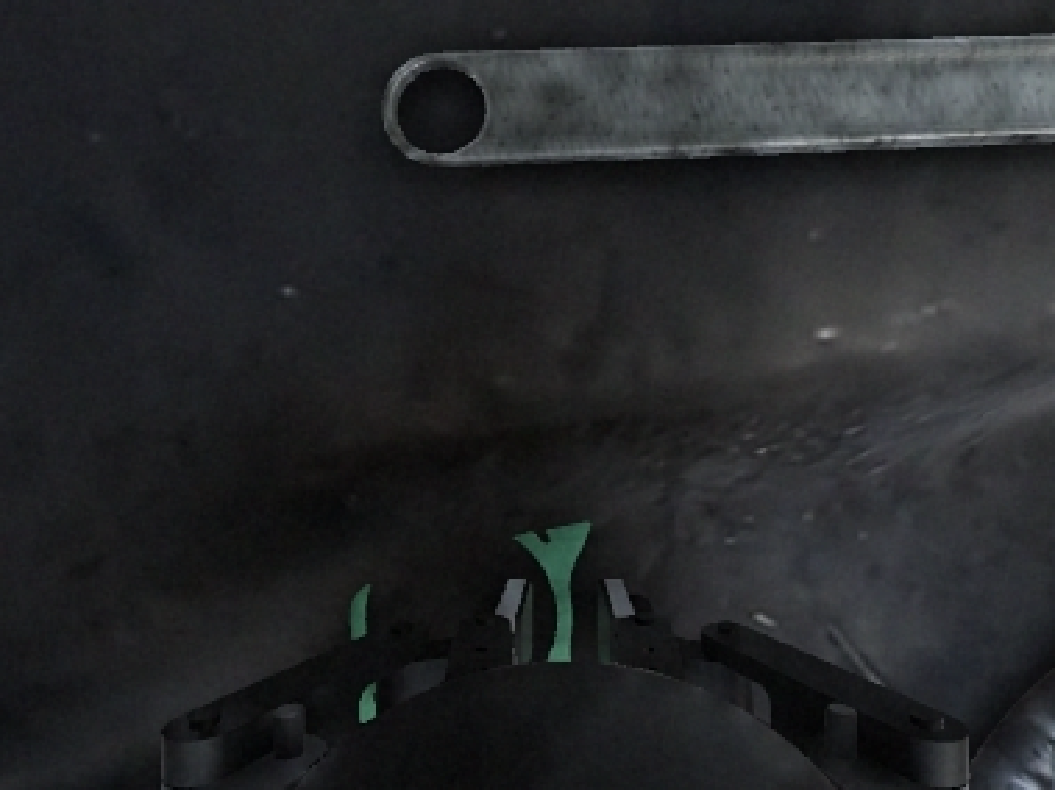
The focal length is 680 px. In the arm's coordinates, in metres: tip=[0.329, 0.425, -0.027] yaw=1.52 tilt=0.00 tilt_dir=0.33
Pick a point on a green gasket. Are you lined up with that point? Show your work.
Green gasket: pixel (560, 546)
Going straight down, the gripper lands at: (565, 611)
Error right in the image ≈ -0.001 m
Error up in the image ≈ 0.019 m
Image right, in the arm's axes = (cos(yaw), sin(yaw)) = (cos(1.52), sin(1.52)) = (0.051, 0.999)
Image up, in the arm's axes = (-sin(yaw), cos(yaw)) = (-0.999, 0.051)
Move = error right × image right + error up × image up = -0.001 × (0.051, 0.999) + 0.019 × (-0.999, 0.051) = (-0.019, 0.000) m
New position = tip + move = (0.329, 0.425) + (-0.019, 0.000) = (0.310, 0.425) m
Length of the move = √((-0.019)² + 0.000²) = 0.019 m
Lined up (within 0.02 m)? 0.019 < 0.02, so yes
